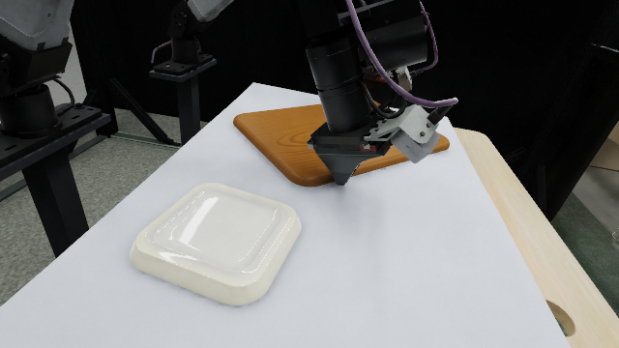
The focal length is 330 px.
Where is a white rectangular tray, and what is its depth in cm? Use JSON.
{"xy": [244, 236], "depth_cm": 35.3}
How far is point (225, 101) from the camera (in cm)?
201.3
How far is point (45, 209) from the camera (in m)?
0.525
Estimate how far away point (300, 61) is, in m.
1.745
